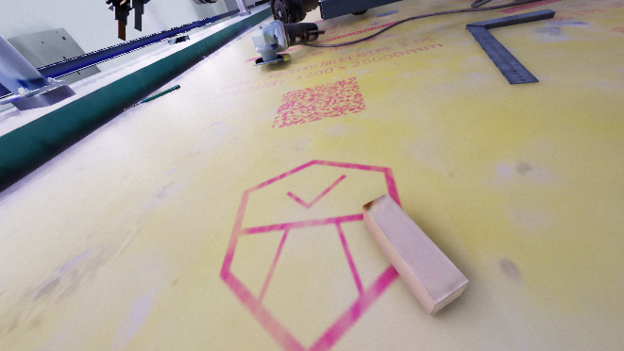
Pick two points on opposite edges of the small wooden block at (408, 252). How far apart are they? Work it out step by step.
Actual span ≈ 2.8 cm
Edge pixels: (392, 264), (429, 237)
Span in pixels = √((429 - 392)² + (264 - 237)²) = 46 px
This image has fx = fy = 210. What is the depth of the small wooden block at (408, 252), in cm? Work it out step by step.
Distance from the camera = focal length · actual span / span in pixels = 210 · 2.8 / 46 = 12.8 cm
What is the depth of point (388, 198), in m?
0.141
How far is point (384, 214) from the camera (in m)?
0.134
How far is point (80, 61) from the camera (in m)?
0.634
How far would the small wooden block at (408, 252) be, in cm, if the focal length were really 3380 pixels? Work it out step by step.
Distance from the camera = focal length · actual span / span in pixels = 3380 · 2.8 / 46 = 205.7 cm
